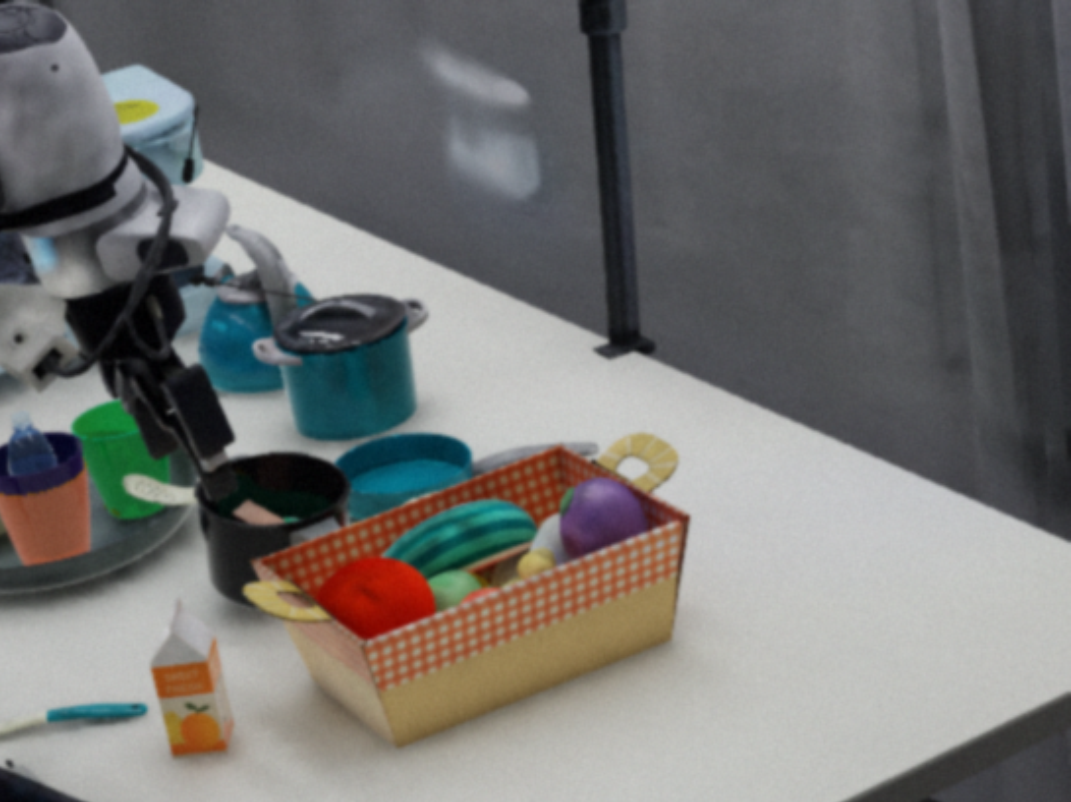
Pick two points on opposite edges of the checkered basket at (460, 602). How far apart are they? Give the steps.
Actual size ≈ 28.9 cm
Edges: (303, 662), (689, 516)
Size in pixels = √((689 − 303)² + (662 − 516)²) = 413 px
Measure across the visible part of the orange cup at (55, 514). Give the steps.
Actual size ≈ 6.8 cm
Edges: (4, 525), (90, 507)
Size in pixels = √((90 − 4)² + (525 − 507)²) = 88 px
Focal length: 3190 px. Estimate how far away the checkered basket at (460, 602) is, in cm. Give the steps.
Distance from the camera = focal length × actual size ÷ size in pixels = 3190 × 28.9 ÷ 413 = 223.2 cm
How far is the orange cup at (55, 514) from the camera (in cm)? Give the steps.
Distance from the camera = focal length × actual size ÷ size in pixels = 3190 × 6.8 ÷ 88 = 246.5 cm
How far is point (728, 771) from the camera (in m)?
2.086
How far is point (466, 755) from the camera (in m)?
2.160
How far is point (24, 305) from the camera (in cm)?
206.5
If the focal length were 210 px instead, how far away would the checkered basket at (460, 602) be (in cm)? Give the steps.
Distance from the camera = focal length × actual size ÷ size in pixels = 210 × 28.9 ÷ 413 = 14.7 cm
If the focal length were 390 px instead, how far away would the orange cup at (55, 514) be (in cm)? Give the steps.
Distance from the camera = focal length × actual size ÷ size in pixels = 390 × 6.8 ÷ 88 = 30.1 cm
